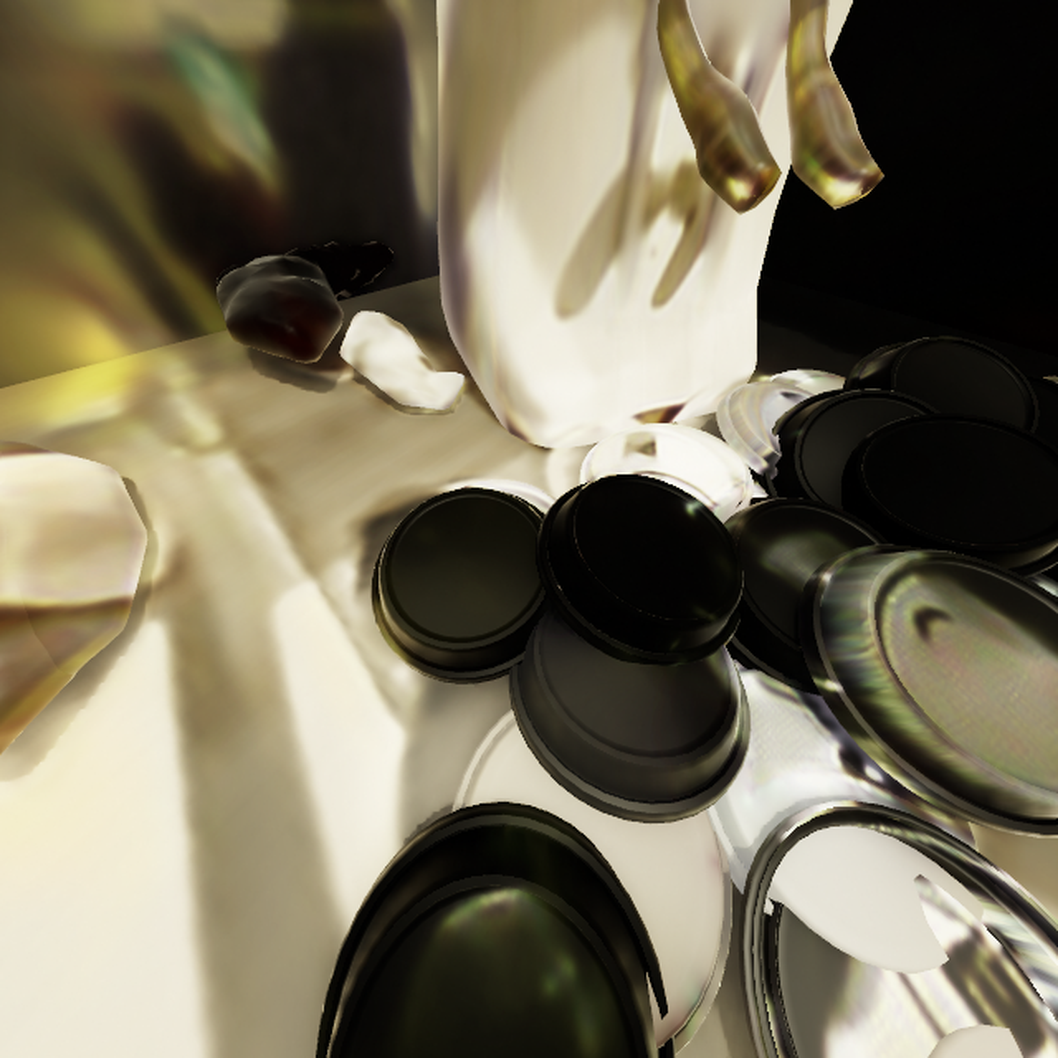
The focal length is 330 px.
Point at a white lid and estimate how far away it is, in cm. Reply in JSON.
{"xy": [685, 936], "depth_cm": 9.1}
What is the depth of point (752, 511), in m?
0.148
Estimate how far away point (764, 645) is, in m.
0.129
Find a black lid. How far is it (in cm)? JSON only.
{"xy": [625, 604], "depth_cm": 11.3}
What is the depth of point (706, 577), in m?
0.127
